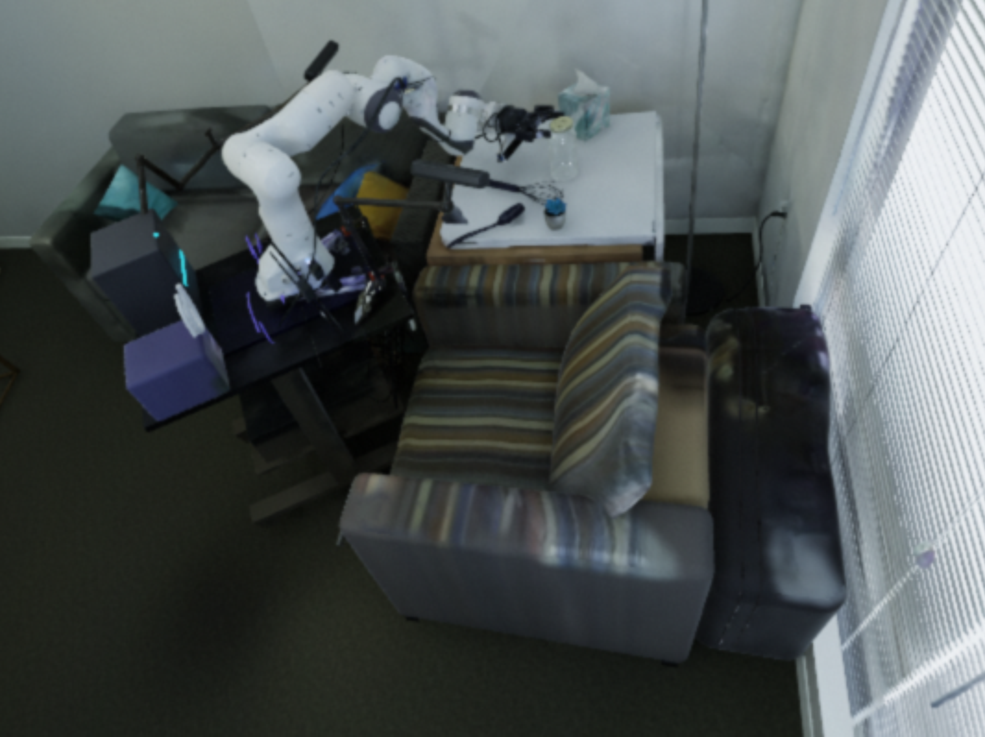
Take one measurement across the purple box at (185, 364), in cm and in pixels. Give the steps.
Physical span ≈ 25.3 cm
Edge pixels: (127, 389), (220, 349)
Apparent span = √((220 − 127)² + (389 − 349)²) = 101 px
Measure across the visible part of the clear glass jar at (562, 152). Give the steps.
Physical span ≈ 14.5 cm
Edge pixels: (561, 133), (564, 180)
Apparent span = √((564 − 561)² + (180 − 133)²) = 47 px
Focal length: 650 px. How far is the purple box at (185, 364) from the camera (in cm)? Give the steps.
Depth = focal length × physical span ÷ apparent span = 650 × 25.3 ÷ 101 = 162.8 cm
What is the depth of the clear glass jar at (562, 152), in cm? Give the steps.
Depth = focal length × physical span ÷ apparent span = 650 × 14.5 ÷ 47 = 200.5 cm
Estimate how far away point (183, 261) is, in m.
1.890
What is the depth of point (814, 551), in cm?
136.6
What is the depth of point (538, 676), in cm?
176.1
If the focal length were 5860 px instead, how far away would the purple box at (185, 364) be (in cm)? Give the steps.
Depth = focal length × physical span ÷ apparent span = 5860 × 25.3 ÷ 101 = 1467.9 cm
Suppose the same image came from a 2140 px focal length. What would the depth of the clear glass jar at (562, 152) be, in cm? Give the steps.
Depth = focal length × physical span ÷ apparent span = 2140 × 14.5 ÷ 47 = 660.2 cm
